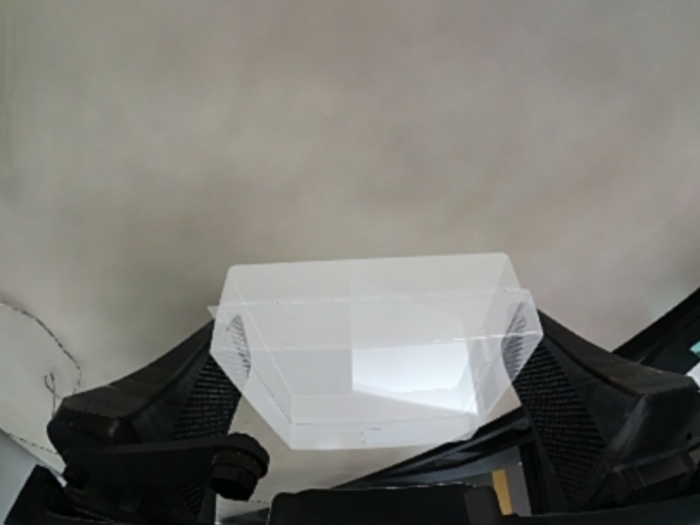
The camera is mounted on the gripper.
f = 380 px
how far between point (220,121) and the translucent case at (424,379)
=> About 0.102 meters
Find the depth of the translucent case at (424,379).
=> About 0.108 meters
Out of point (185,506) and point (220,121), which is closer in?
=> Point (185,506)
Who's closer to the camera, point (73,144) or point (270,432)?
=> Point (73,144)
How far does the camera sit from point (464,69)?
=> About 0.100 meters
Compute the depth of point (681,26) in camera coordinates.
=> About 0.075 meters
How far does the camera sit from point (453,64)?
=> About 0.099 meters
